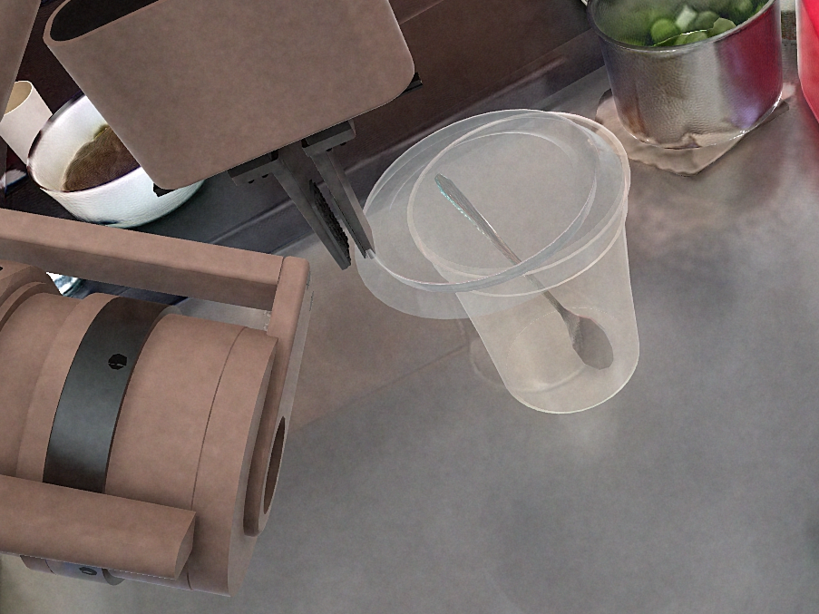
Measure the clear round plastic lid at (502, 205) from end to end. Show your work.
Actual size ~ 15.7 cm
Edge pixels: (360, 277), (613, 150)
Size in pixels = sqrt((613 - 360)**2 + (277 - 150)**2) = 283 px
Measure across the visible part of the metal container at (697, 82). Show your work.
Actual size ~ 14.0 cm
Edge pixels: (603, 57), (781, 53)
Size in pixels = sqrt((781 - 603)**2 + (57 - 53)**2) = 178 px
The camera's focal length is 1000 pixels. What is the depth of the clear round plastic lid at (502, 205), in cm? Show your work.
Distance from the camera = focal length * actual size / size in pixels = 1000 * 15.7 / 283 = 55.5 cm
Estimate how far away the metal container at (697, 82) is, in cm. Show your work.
Distance from the camera = focal length * actual size / size in pixels = 1000 * 14.0 / 178 = 78.7 cm
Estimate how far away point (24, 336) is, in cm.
22.8
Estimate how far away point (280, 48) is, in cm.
45.7
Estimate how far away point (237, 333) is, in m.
0.240
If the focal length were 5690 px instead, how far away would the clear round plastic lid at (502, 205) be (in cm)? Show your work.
Distance from the camera = focal length * actual size / size in pixels = 5690 * 15.7 / 283 = 315.7 cm
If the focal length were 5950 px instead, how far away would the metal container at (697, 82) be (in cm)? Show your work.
Distance from the camera = focal length * actual size / size in pixels = 5950 * 14.0 / 178 = 468.0 cm
